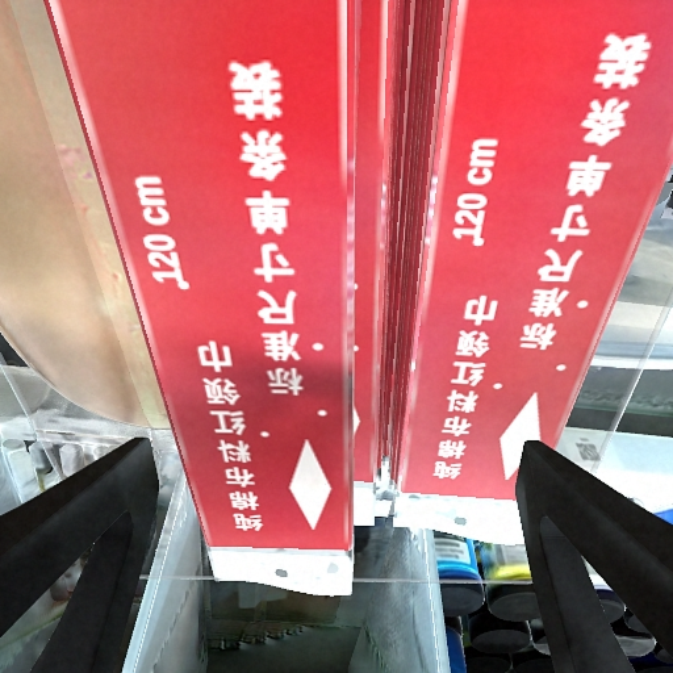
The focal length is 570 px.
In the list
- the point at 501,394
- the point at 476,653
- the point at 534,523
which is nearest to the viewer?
the point at 534,523

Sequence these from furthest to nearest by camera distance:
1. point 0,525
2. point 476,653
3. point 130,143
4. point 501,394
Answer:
1. point 476,653
2. point 501,394
3. point 130,143
4. point 0,525

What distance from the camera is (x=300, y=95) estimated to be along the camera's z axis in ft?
0.391

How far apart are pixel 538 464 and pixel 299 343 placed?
0.260ft

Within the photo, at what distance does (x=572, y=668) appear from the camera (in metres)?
0.090

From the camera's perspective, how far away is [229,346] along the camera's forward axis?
16.5 cm

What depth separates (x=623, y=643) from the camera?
1.645 ft

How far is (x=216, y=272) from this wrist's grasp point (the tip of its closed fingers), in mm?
62

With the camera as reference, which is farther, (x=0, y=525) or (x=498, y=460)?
(x=498, y=460)

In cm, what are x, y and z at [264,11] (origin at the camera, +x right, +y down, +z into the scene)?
(-1.4, -6.3, 11.0)

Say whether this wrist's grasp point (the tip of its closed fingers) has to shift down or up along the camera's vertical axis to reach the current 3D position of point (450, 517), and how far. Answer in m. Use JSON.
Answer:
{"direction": "down", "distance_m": 0.058}

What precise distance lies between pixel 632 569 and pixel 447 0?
0.400 feet

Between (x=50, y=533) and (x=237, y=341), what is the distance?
90 millimetres

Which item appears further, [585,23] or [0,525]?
[585,23]

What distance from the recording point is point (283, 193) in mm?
134

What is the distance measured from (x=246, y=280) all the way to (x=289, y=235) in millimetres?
18

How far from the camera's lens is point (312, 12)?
0.109m

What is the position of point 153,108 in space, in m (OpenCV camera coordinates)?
(-0.040, -0.049, 0.122)

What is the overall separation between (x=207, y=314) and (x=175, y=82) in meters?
0.061

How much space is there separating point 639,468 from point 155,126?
1.778ft

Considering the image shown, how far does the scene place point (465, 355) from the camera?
0.195m

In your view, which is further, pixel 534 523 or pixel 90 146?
pixel 90 146

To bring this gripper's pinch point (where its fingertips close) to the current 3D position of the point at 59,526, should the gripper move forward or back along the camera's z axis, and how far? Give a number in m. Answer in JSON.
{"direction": "back", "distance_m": 0.036}

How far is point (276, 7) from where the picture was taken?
10.9 centimetres

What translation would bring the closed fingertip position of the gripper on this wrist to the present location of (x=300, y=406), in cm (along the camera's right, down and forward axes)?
(-1.1, -0.3, 6.4)

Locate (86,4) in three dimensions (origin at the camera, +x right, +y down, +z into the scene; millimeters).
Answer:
(-49, -64, 110)

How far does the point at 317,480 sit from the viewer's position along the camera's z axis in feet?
0.669
